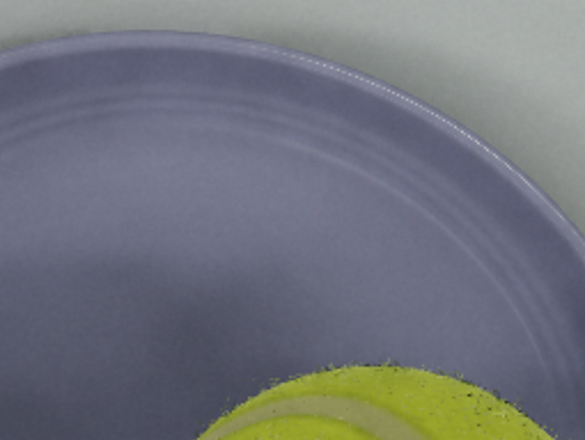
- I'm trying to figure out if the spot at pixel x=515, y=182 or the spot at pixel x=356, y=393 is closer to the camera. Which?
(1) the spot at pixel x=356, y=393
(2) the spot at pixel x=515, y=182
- 1
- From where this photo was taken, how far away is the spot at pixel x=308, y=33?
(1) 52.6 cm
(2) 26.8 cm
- 2
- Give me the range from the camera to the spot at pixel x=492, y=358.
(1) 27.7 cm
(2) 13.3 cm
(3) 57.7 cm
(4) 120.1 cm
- 1
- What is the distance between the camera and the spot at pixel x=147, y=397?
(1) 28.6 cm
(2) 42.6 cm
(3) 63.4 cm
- 1
